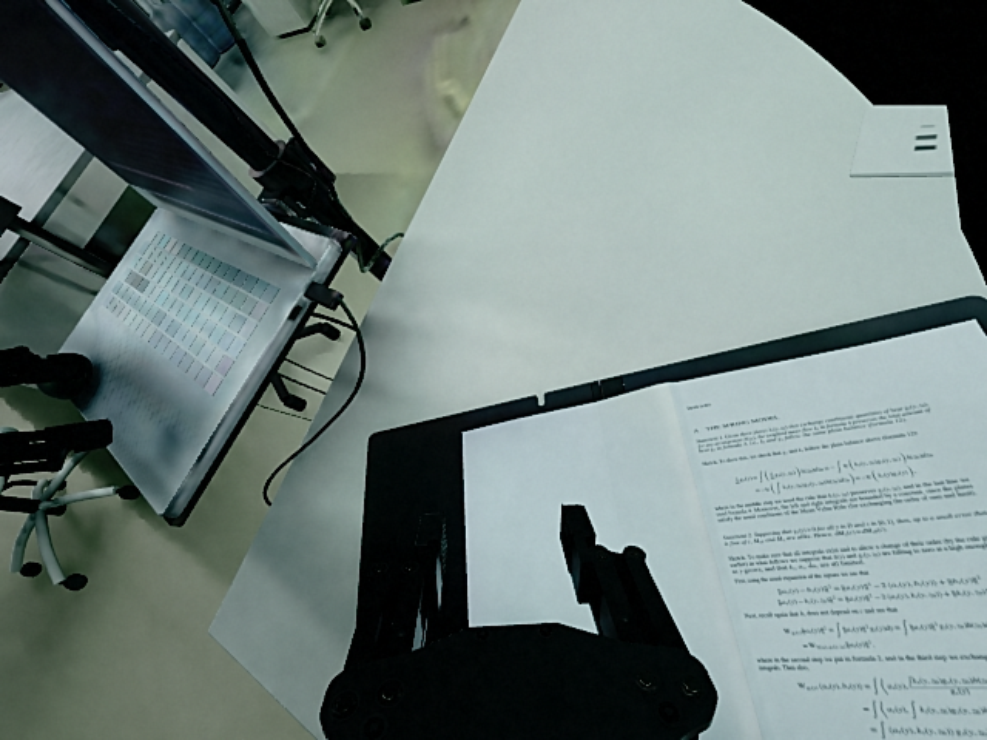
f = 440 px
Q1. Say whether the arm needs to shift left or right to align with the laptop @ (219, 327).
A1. It's left for the laptop @ (219, 327).

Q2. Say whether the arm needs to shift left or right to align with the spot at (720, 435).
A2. It's right for the spot at (720, 435).

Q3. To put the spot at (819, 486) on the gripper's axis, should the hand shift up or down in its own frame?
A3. The gripper should go down.

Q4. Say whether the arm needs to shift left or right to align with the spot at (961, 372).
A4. It's right for the spot at (961, 372).

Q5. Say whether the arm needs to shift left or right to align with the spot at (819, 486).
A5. It's right for the spot at (819, 486).

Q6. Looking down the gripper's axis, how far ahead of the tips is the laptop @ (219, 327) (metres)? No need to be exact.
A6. Roughly 0.27 metres ahead of the tips.

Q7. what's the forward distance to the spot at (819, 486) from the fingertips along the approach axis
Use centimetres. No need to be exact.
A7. Approximately 9 centimetres.

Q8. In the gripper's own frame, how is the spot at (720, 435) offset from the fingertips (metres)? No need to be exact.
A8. Move 0.16 metres to the right, 0.04 metres down and 0.13 metres forward.

